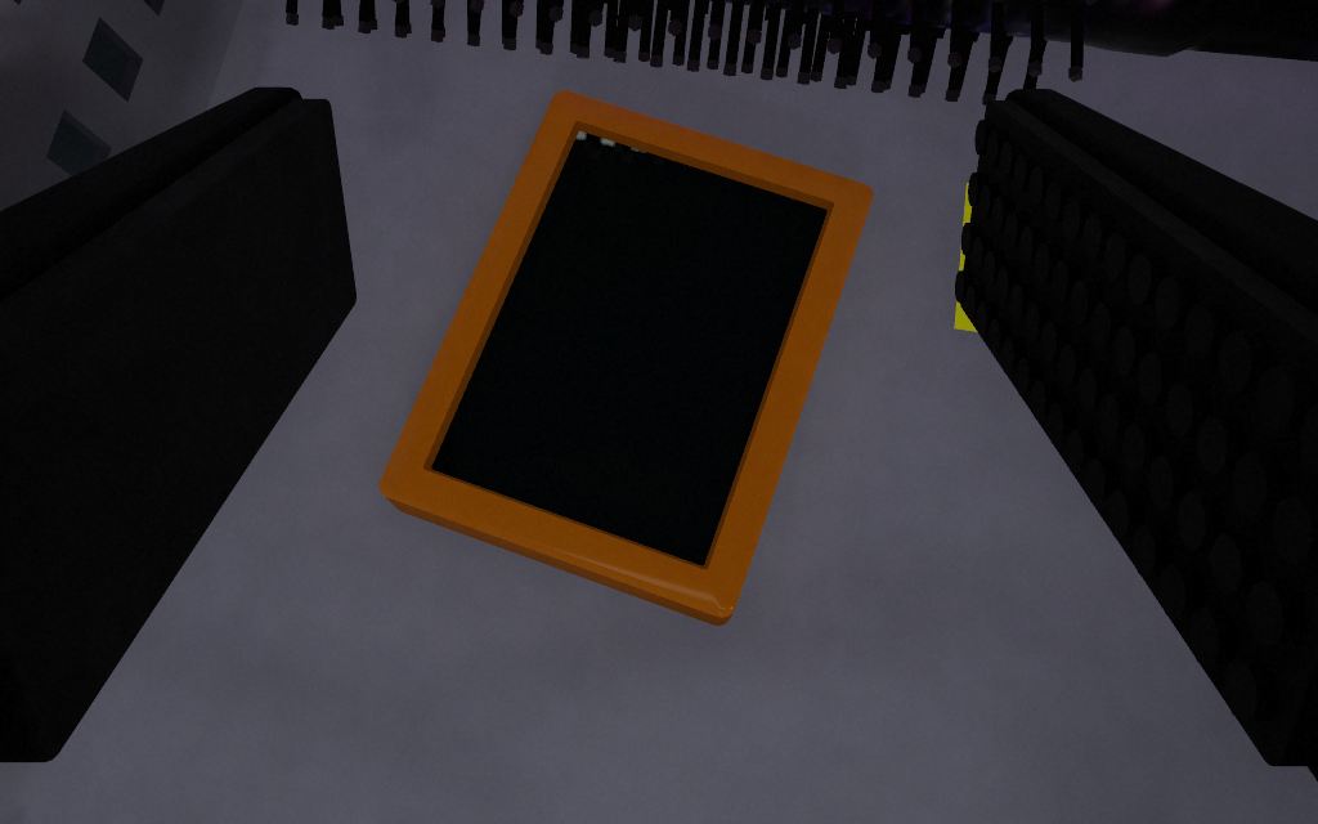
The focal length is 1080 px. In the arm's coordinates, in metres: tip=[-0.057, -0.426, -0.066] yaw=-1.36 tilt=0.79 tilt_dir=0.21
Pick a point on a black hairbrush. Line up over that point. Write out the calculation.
Black hairbrush: pixel (1245, 17)
Where the gripper would land: (654, 255)
Offset right in the image ≈ 0.065 m
Offset up in the image ≈ 0.023 m
Image right, in the arm's axes = (cos(yaw), sin(yaw)) = (cos(-1.36), sin(-1.36)) = (0.209, -0.978)
Image up, in the arm's axes = (-sin(yaw), cos(yaw)) = (0.978, 0.209)
Move = offset right × image right + offset up × image up = 0.065 × (0.209, -0.978) + 0.023 × (0.978, 0.209) = (0.036, -0.059) m
New position = tip + move = (-0.057, -0.426) + (0.036, -0.059) = (-0.021, -0.485) m
Distance to move = √(0.036² + (-0.059)²) = 0.069 m
Lined up to begin with (within 0.02 m)? 0.069 ≥ 0.02, so no
